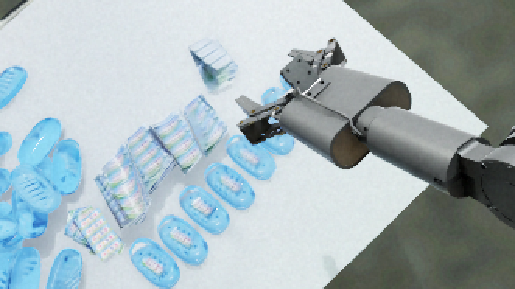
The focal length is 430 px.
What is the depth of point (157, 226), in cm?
83.0
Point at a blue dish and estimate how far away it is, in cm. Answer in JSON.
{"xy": [226, 176], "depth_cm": 83.1}
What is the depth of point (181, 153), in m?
0.814
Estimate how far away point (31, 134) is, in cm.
88.8
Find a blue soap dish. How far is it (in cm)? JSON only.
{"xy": [64, 263], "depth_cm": 82.7}
